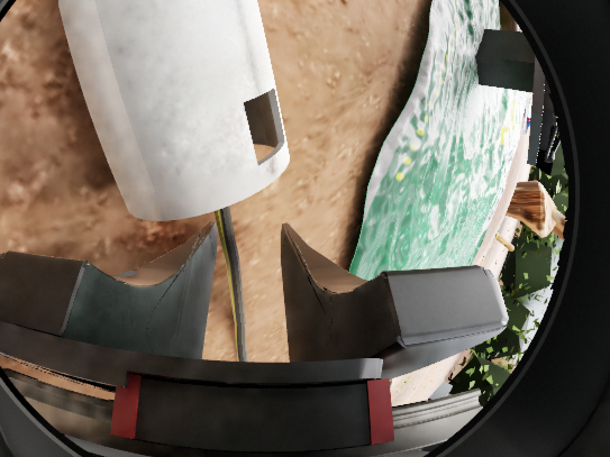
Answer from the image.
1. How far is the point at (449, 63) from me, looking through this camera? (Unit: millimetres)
about 250 millimetres
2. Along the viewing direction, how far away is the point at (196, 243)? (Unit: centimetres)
about 11.0 centimetres
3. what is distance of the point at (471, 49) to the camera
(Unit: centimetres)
about 28.2 centimetres
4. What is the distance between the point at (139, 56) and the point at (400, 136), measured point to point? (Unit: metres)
about 0.201 metres
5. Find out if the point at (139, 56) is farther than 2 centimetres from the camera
yes
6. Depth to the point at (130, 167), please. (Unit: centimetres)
about 7.4 centimetres
